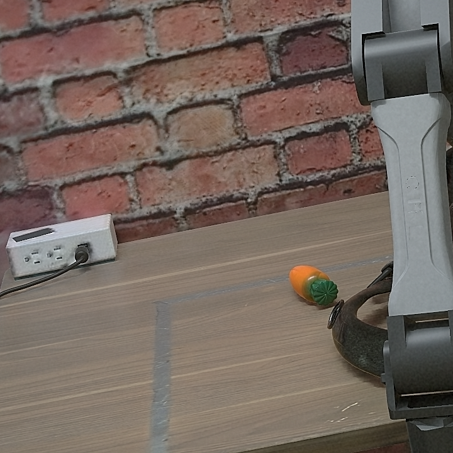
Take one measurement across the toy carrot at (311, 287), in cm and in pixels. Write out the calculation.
True size ≈ 3.6 cm
Endpoints: (304, 298), (322, 271)
Size in the image = √((322 − 304)² + (298 − 271)²) = 32 px
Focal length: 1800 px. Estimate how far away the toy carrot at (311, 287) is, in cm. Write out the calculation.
Distance from the camera = focal length × true size / size in the image = 1800 × 3.6 / 32 = 202.5 cm
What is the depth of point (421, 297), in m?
1.56
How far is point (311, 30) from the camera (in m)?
2.34
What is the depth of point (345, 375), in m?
1.85
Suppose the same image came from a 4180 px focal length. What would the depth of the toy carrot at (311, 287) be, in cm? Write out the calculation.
Distance from the camera = focal length × true size / size in the image = 4180 × 3.6 / 32 = 470.2 cm
